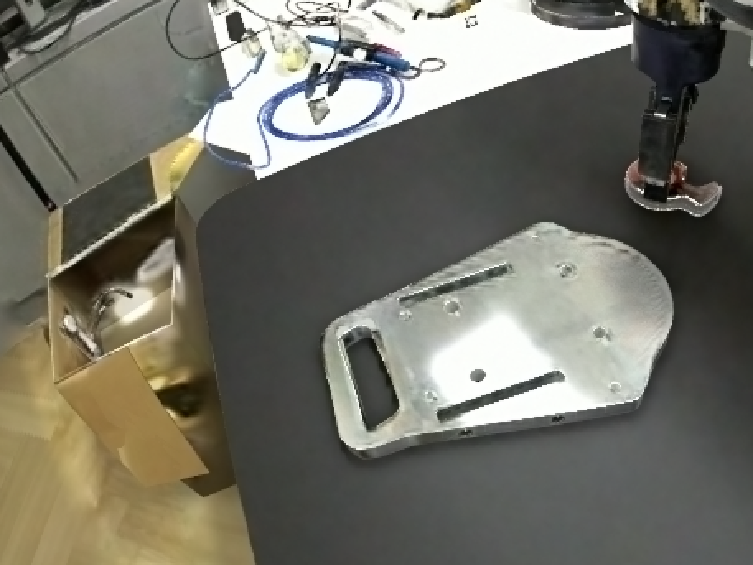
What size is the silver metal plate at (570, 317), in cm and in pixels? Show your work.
Physical size: about 28.4 cm
Opposite edges: (324, 364), (672, 302)
Size in pixels = sqrt((672 - 324)^2 + (364 - 302)^2) = 353 px
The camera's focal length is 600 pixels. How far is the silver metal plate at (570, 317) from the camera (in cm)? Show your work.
Depth = focal length * physical size / size in pixels = 600 * 28.4 / 353 = 48.3 cm
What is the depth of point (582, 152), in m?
0.60
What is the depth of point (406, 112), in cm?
74.6
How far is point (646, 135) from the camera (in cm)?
42.5
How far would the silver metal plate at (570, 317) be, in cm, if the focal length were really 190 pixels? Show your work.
Depth = focal length * physical size / size in pixels = 190 * 28.4 / 353 = 15.3 cm
